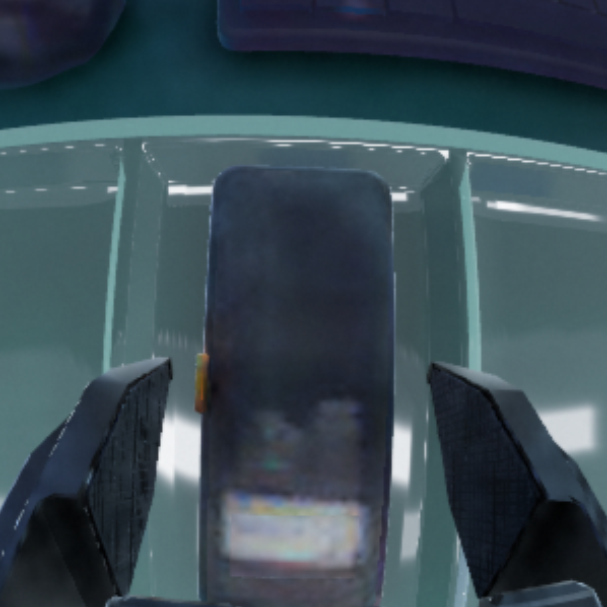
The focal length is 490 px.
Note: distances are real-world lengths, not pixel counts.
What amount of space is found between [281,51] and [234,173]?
0.189ft

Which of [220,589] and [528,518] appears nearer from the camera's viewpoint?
[528,518]

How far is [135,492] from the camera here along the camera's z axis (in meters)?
0.075

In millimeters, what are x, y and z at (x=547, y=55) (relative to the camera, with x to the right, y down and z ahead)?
(86, -86, 143)

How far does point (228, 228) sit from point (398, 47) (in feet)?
0.279

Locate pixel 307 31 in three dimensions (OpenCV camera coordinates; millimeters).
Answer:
(3, -84, 137)

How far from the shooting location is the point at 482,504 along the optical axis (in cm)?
7.4

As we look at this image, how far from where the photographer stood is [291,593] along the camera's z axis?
0.339 ft

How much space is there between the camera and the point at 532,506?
0.190 ft

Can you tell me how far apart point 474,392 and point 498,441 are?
0.043 feet

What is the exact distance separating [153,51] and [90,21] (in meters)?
0.024

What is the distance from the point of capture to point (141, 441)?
7.9 centimetres

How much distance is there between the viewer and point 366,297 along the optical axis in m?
0.116

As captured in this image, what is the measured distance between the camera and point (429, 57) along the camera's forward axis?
0.482 ft

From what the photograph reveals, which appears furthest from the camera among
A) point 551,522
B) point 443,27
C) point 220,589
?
point 443,27

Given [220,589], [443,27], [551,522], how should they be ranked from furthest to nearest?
[443,27], [220,589], [551,522]

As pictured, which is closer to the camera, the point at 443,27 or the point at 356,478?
the point at 356,478

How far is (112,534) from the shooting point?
62 mm

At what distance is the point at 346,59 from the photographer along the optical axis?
0.147 metres

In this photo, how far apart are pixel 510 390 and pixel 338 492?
50mm

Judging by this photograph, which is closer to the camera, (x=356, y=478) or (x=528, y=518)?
(x=528, y=518)

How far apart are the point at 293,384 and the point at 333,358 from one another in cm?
1.1

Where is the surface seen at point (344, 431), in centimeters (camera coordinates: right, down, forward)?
(1.0, 2.9, 11.1)
